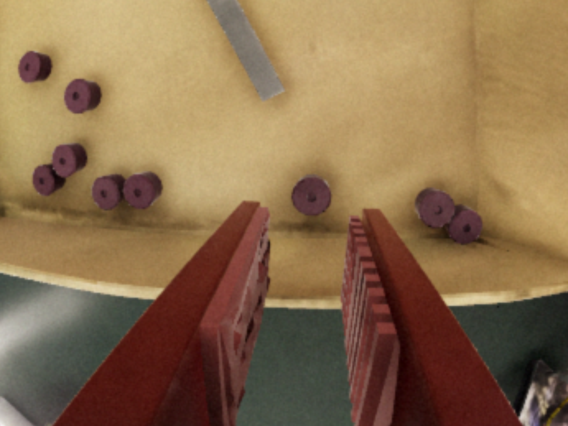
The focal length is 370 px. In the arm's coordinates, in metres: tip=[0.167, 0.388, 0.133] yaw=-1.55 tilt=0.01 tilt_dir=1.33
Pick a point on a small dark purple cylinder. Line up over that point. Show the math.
Small dark purple cylinder: at (307, 199)
Going straight down, the gripper lands at: (312, 202)
Gap right in the picture: about -0.002 m
Gap up in the picture: about 0.000 m
Picture right, in the arm's axes = (cos(yaw), sin(yaw)) = (cos(-1.55), sin(-1.55)) = (0.021, -1.000)
Picture up, in the arm's axes = (-sin(yaw), cos(yaw)) = (1.000, 0.021)
Move = gap right * picture right + gap up * picture up = -0.002 * (0.021, -1.000) + 0.000 * (1.000, 0.021) = (0.000, 0.002) m
New position = tip + move = (0.167, 0.388) + (0.000, 0.002) = (0.167, 0.390) m
Distance to move = sqrt(0.000^2 + 0.002^2) = 0.002 m
Lined up already (within 0.02 m)? 0.002 < 0.02, so yes
